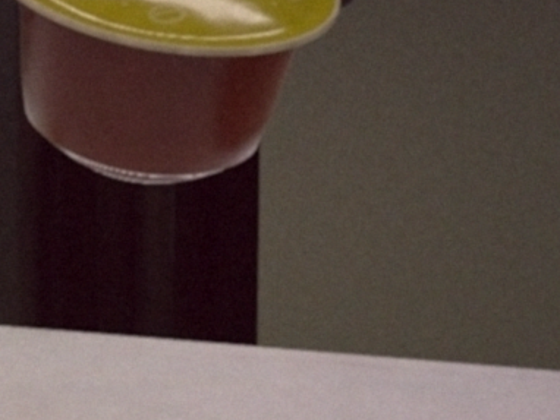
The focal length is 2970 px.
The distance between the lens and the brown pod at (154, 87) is 46 centimeters.
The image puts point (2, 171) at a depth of 112 centimeters.
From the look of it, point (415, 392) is 73 centimeters from the camera.
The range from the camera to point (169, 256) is 113 centimeters.
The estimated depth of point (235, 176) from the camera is 113 centimeters.
